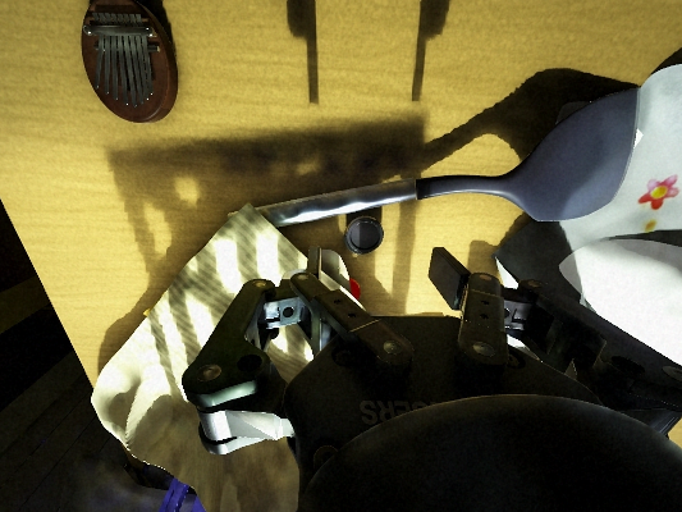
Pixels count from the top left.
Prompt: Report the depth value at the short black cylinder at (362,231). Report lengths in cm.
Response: approximately 22.6 cm

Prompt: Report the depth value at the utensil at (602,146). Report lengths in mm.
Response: approximately 206 mm

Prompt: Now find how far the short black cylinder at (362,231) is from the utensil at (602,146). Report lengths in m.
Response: approximately 0.184 m

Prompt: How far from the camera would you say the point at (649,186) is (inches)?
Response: approximately 9.3 in

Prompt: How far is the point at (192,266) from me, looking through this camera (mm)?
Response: approximately 210 mm

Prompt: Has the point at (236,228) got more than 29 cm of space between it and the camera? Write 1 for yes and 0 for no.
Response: 0

